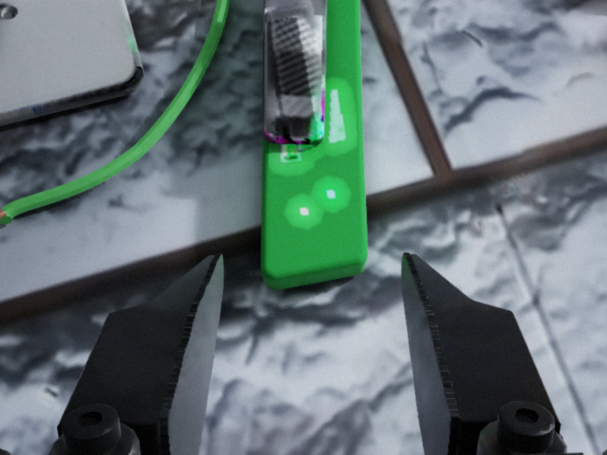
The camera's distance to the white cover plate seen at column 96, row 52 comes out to 20.9 cm.
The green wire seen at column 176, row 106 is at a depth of 20.4 cm.
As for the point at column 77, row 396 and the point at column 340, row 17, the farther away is the point at column 340, row 17.
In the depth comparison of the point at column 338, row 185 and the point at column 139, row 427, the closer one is the point at column 139, row 427.
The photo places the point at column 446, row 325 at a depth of 11.7 cm.
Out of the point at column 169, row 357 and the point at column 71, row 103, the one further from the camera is the point at column 71, row 103.
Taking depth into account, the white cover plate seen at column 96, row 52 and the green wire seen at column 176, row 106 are 2.6 cm apart.
